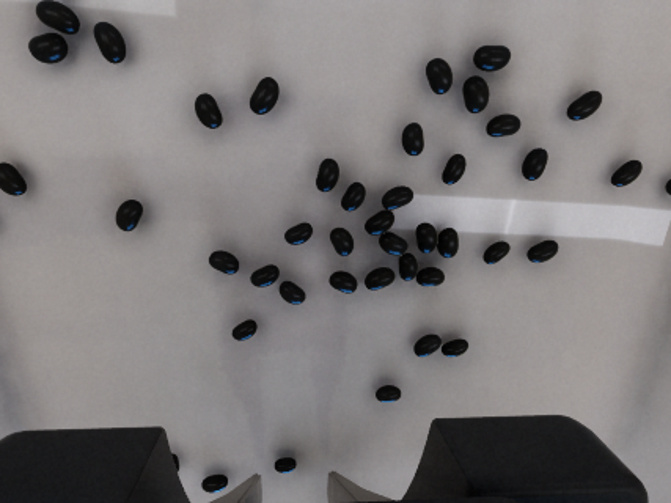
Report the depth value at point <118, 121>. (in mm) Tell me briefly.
Around 100 millimetres.

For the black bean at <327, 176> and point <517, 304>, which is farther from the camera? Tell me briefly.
Point <517, 304>.

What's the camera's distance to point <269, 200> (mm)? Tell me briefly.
Roughly 113 millimetres from the viewpoint.

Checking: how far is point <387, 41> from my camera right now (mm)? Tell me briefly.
Somewhere near 104 millimetres.

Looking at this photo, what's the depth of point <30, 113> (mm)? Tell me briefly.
96 millimetres from the camera.

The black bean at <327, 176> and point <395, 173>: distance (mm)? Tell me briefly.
Estimated: 22 millimetres.

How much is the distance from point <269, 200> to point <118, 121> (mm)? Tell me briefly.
approx 46 millimetres

